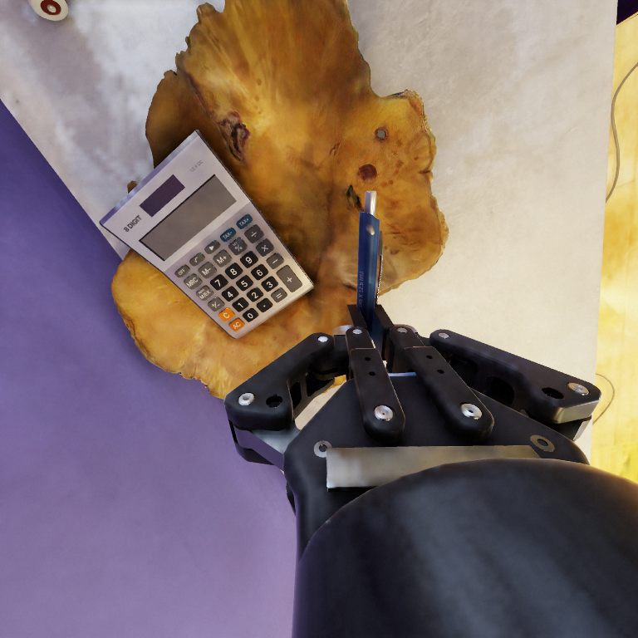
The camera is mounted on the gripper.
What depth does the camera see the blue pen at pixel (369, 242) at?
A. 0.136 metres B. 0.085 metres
A. 0.136 metres

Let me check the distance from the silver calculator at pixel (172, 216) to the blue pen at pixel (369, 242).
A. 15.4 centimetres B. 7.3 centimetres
A. 15.4 centimetres

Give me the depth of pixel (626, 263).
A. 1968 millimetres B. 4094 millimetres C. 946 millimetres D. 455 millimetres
C. 946 millimetres

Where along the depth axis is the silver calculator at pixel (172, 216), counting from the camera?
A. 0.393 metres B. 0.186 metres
B. 0.186 metres

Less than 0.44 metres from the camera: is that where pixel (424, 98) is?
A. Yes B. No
A. Yes

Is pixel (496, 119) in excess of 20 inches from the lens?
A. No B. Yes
A. No

